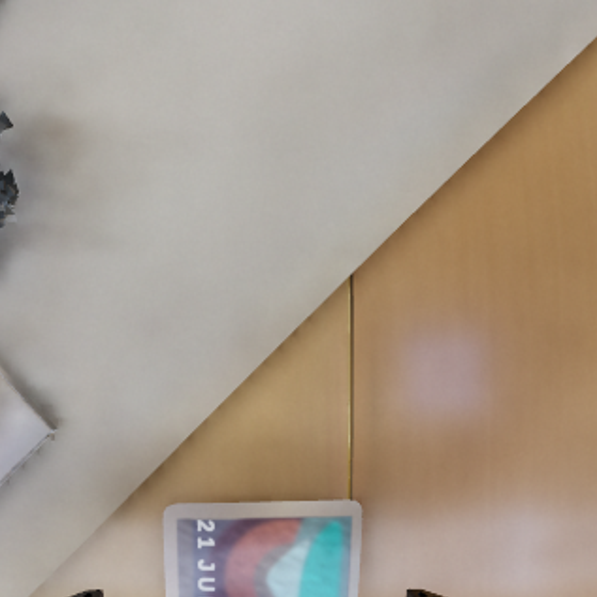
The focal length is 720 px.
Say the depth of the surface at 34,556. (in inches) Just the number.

8.4

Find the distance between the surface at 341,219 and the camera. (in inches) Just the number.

9.0

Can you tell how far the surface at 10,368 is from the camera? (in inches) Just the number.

8.5

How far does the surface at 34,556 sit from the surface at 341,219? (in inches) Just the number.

5.8

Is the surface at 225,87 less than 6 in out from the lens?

No

